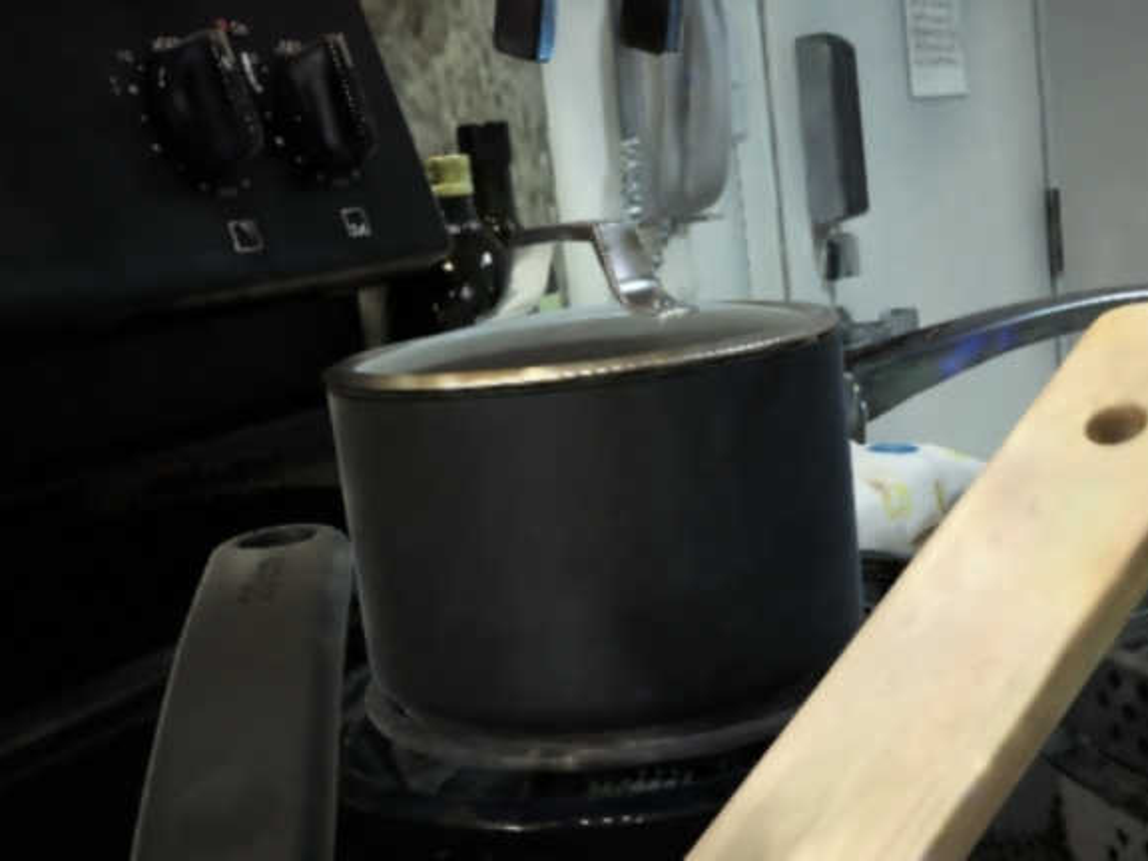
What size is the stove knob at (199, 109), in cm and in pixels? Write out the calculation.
Actual size ≈ 5.6 cm
Opposite edges: (174, 44), (226, 178)
Size in the image = √((226 - 174)² + (178 - 44)²) = 144 px
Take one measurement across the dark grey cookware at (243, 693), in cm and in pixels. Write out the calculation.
Actual size ≈ 2.9 cm
Opposite edges: (167, 688), (340, 700)
Size in the image = √((340 - 167)² + (700 - 688)²) = 173 px
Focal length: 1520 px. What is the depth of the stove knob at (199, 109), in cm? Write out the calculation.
Distance from the camera = focal length · actual size / size in the image = 1520 · 5.6 / 144 = 59.1 cm
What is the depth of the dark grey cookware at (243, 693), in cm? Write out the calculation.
Distance from the camera = focal length · actual size / size in the image = 1520 · 2.9 / 173 = 25.5 cm
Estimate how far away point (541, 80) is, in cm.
101.9
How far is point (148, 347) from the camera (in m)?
0.656
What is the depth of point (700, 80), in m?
1.100
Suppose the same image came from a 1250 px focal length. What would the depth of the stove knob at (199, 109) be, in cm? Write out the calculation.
Distance from the camera = focal length · actual size / size in the image = 1250 · 5.6 / 144 = 48.6 cm
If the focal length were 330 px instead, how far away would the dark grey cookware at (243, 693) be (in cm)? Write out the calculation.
Distance from the camera = focal length · actual size / size in the image = 330 · 2.9 / 173 = 5.5 cm
